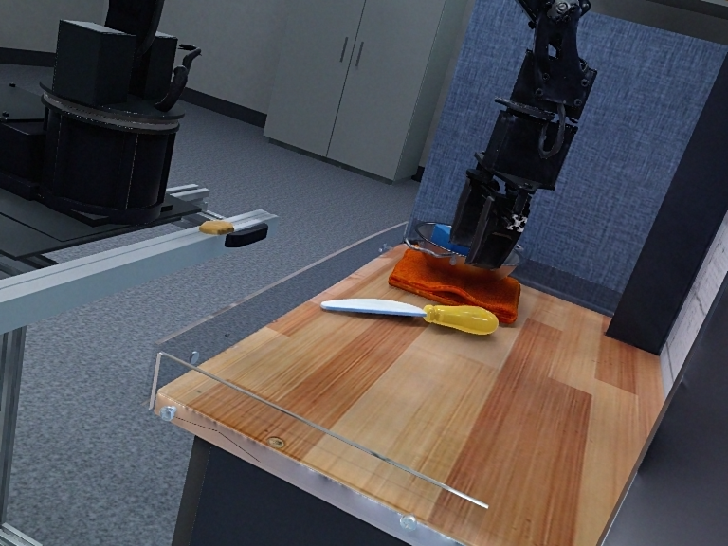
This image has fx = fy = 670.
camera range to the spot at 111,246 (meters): 2.01
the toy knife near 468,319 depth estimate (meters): 0.47
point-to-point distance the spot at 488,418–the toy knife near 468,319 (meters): 0.11
